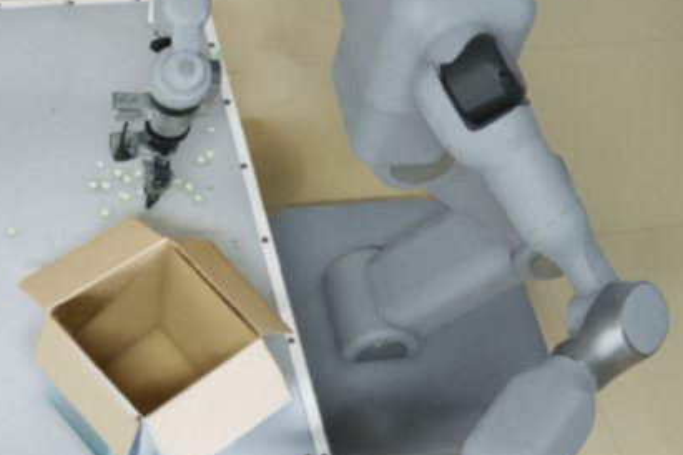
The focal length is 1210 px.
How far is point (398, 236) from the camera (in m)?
2.431
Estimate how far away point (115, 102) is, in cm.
180.3
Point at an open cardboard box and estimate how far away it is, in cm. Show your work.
Position in the image: (165, 308)
Edge pixels: (58, 410), (243, 277)
Apparent span = √((243 - 58)² + (410 - 277)²) = 228 px
Real span ≈ 32.3 cm
Distance from the camera = focal length · real span / apparent span = 1210 · 32.3 / 228 = 171.4 cm
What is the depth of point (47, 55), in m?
2.185
